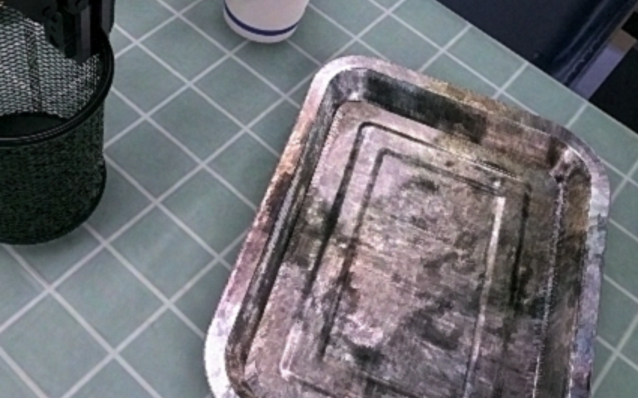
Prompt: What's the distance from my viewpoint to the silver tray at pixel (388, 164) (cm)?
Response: 48.1 centimetres

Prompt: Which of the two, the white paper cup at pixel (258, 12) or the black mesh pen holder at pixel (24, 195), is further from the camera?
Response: the white paper cup

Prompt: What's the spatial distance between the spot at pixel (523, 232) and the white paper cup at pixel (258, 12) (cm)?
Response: 20.8 centimetres

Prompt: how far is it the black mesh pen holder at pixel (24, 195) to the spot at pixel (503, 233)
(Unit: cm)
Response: 27.4 centimetres

